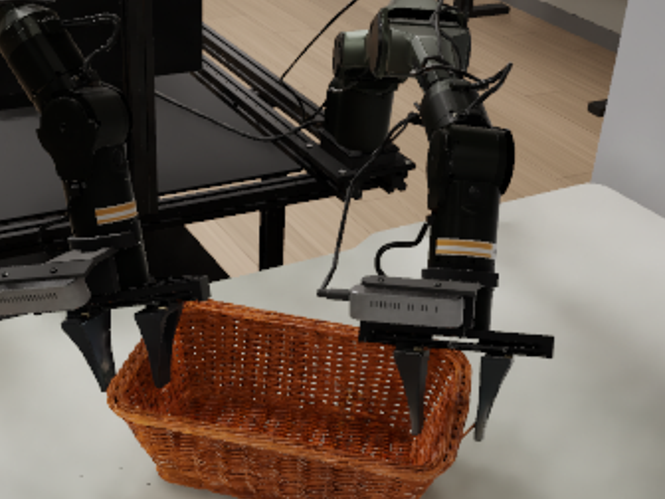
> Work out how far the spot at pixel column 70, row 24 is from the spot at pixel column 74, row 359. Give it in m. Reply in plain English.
That's roughly 0.37 meters.
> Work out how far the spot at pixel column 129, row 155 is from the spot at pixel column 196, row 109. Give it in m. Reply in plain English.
That's roughly 0.36 meters.
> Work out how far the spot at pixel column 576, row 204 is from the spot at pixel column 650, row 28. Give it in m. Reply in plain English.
That's roughly 0.25 meters.
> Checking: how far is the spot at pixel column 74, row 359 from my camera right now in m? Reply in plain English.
The depth is 1.10 meters.
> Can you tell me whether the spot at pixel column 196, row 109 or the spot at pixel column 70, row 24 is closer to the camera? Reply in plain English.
The spot at pixel column 70, row 24 is closer.
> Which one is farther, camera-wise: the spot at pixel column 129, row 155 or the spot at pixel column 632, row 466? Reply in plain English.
The spot at pixel column 129, row 155 is the more distant one.
